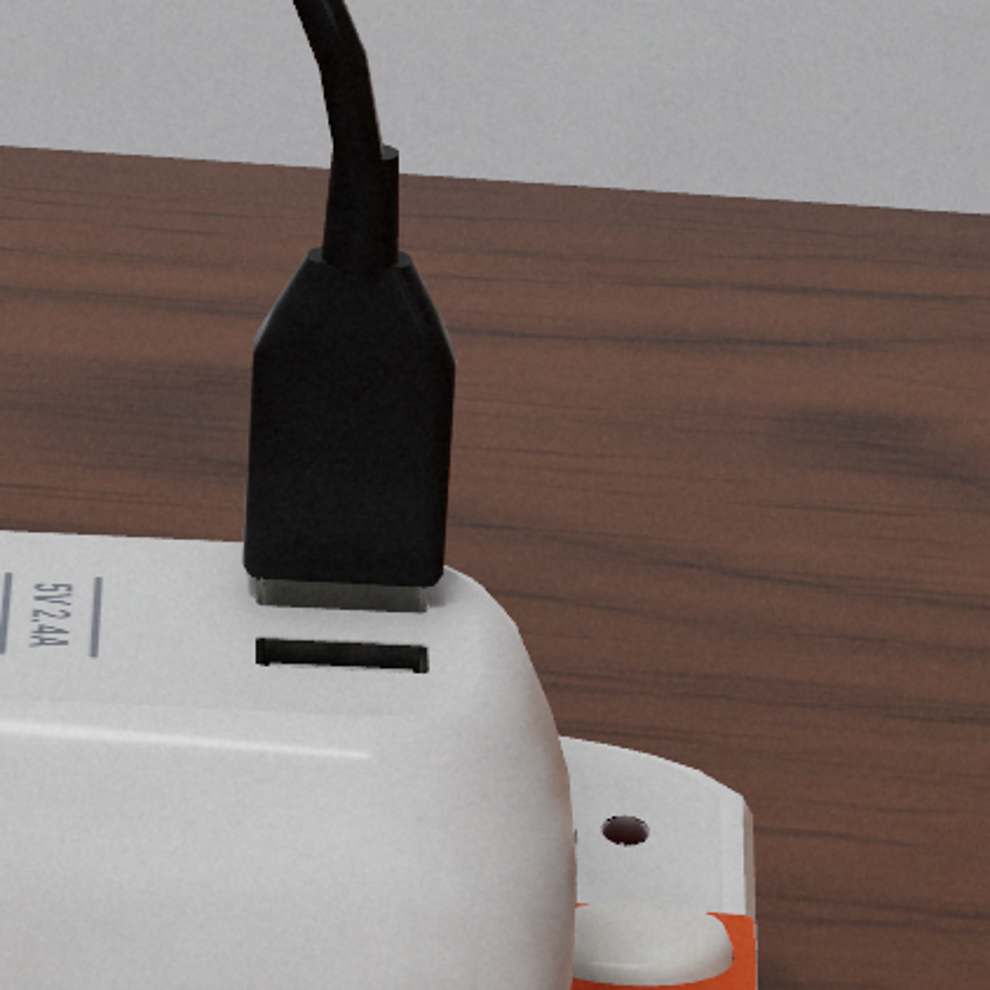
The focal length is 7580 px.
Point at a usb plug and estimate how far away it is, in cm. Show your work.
Location: (315, 430)
Endpoints: (341, 609), (363, 181)
Size in pixels = √((363 − 341)² + (609 − 181)²) = 429 px
True size ≈ 3.5 cm
Depth = focal length × true size / size in pixels = 7580 × 3.5 / 429 = 61.8 cm
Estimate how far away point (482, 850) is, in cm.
56.8
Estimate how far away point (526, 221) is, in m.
0.866
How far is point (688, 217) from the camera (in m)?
0.869
